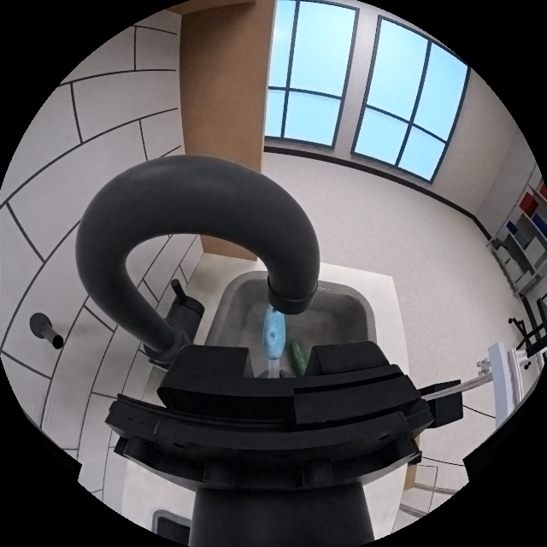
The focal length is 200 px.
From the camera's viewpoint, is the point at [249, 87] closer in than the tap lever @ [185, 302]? yes
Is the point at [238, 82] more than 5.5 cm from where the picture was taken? yes
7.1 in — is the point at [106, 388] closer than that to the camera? yes
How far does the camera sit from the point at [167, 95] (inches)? 3.7 in
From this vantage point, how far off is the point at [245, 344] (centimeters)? 24.9 cm
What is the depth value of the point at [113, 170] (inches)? 3.1 in
